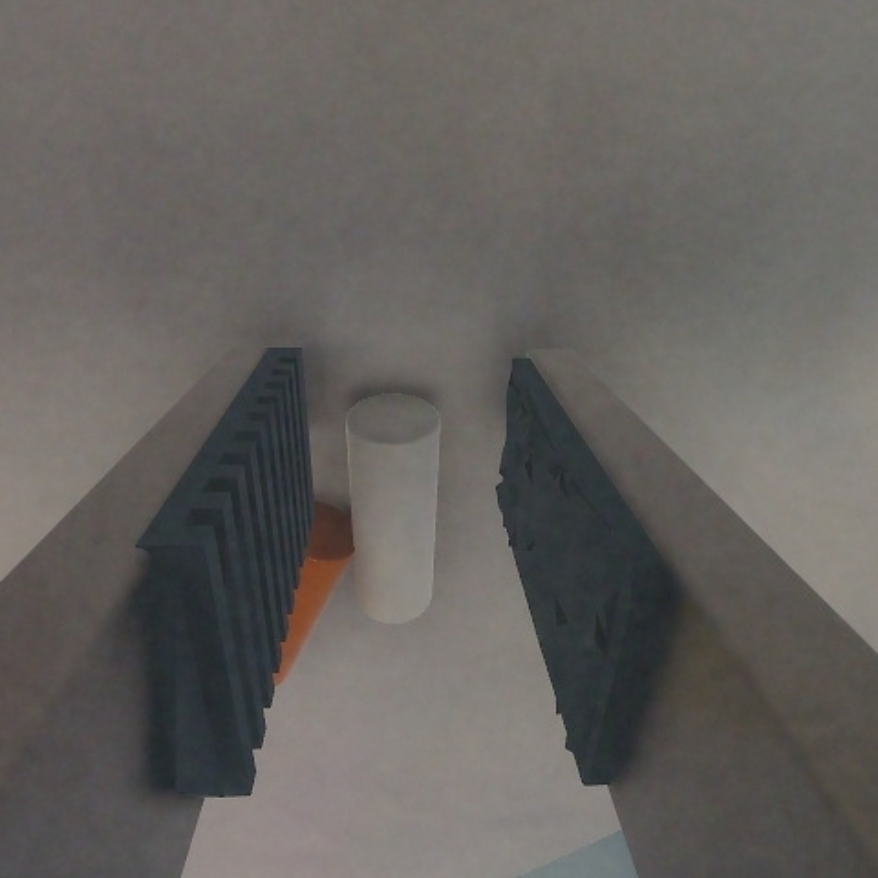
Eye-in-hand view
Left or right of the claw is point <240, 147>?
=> left
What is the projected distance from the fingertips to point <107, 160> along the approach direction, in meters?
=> 0.013 meters
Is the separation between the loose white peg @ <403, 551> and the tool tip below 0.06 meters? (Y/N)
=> Y
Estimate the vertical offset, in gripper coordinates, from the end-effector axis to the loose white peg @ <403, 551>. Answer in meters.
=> down: 0.025 meters
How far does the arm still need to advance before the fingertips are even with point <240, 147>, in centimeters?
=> 1.3 centimeters
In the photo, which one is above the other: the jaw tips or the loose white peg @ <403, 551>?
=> the jaw tips
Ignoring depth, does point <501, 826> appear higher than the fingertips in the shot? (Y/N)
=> N
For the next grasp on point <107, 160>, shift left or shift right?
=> left
